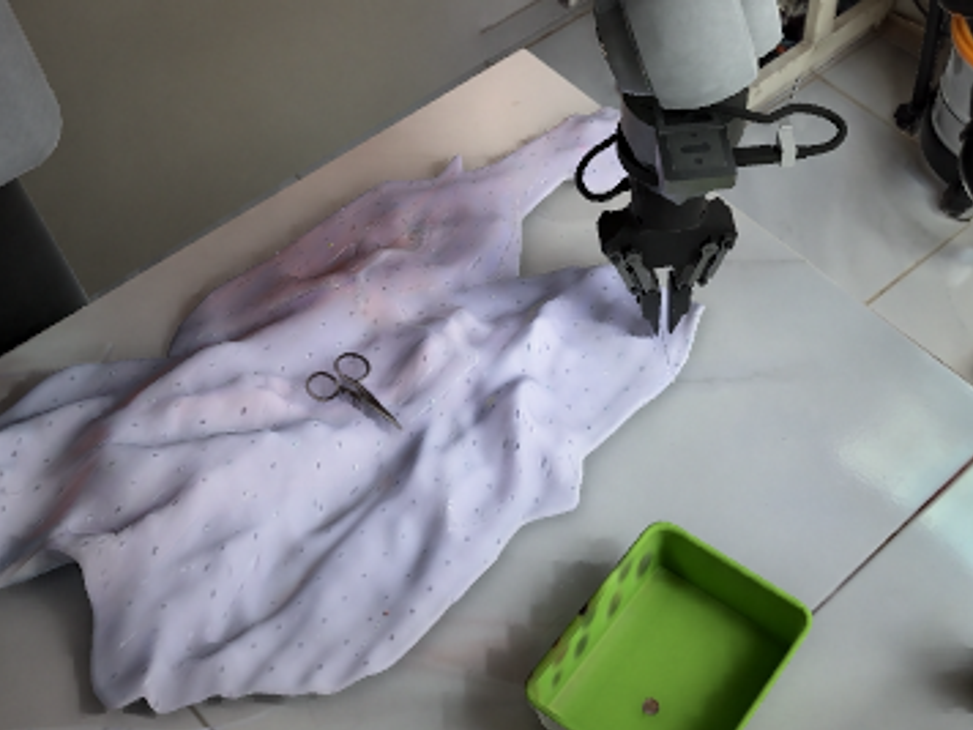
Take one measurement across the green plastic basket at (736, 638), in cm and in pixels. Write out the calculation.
Physical size ≈ 12.4 cm
Opposite edges: (585, 603), (751, 718)
Size in pixels = √((751 - 585)² + (718 - 603)²) = 202 px
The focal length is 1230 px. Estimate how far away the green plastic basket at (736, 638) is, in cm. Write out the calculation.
Distance from the camera = focal length × physical size / size in pixels = 1230 × 12.4 / 202 = 75.5 cm
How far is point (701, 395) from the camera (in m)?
0.919
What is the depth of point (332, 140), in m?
2.283
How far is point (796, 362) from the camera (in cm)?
93.8
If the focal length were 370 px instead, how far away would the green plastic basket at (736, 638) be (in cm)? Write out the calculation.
Distance from the camera = focal length × physical size / size in pixels = 370 × 12.4 / 202 = 22.7 cm
